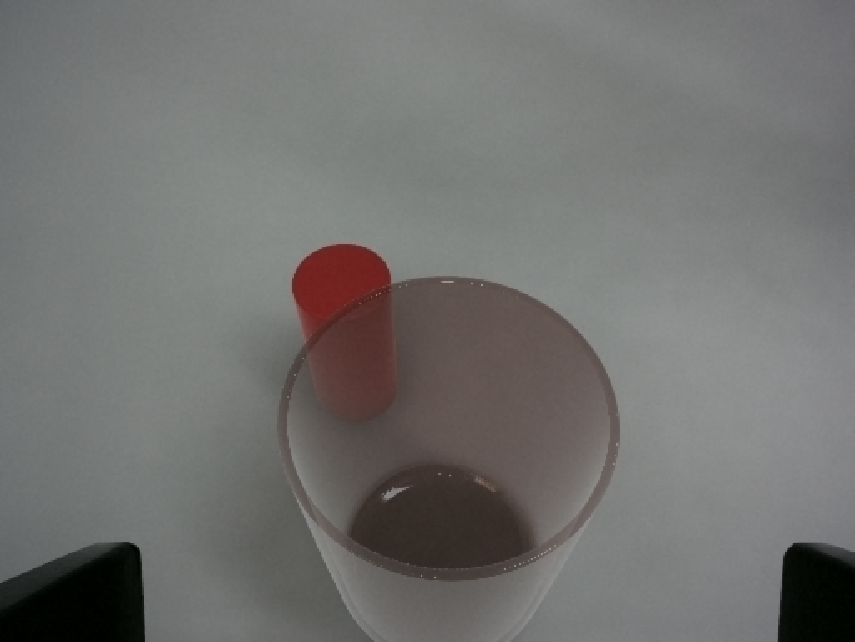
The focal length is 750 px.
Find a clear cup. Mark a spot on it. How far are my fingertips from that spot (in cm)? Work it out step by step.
Where the fingertips would meet: at (461, 599), depth ≈ 11.7 cm
Clear cup: at (419, 417), depth ≈ 21.0 cm
Forward = object depth - fingertip depth = 21.0 - 11.7 = 9.3 cm
Right of the fingertips ≈ -0.7 cm
Down from the fingertips ≈ -1.6 cm
Total distance = √(forward² + right² + down²) = √(9.3² + (-0.7)² + (-1.6)²) = 9.5 cm
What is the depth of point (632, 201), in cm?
30.8
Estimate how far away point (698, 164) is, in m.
0.321
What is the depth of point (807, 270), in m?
0.287
